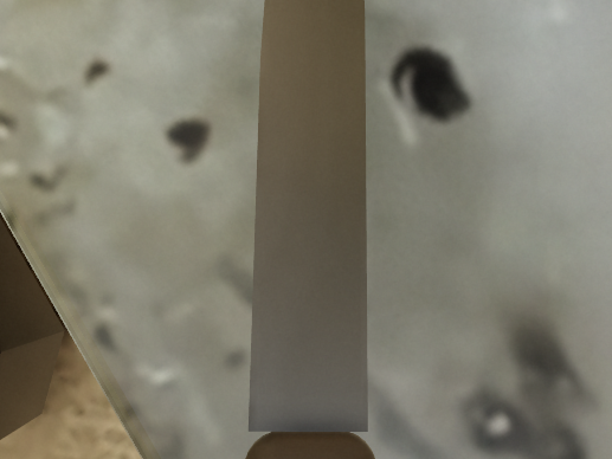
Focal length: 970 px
- The knife at (x=314, y=438) and the spot at pixel (x=143, y=173): which of them is farther from the lens?
[A] the knife at (x=314, y=438)
[B] the spot at pixel (x=143, y=173)
- B
- Give me the depth of the spot at pixel (x=171, y=2).
[A] 430 millimetres
[B] 200 millimetres
- B
- Judging from the image, how far is the spot at pixel (x=143, y=173) from the knife at (x=314, y=438)?
[A] 59 millimetres
[B] 32 millimetres
[C] 110 millimetres
- C
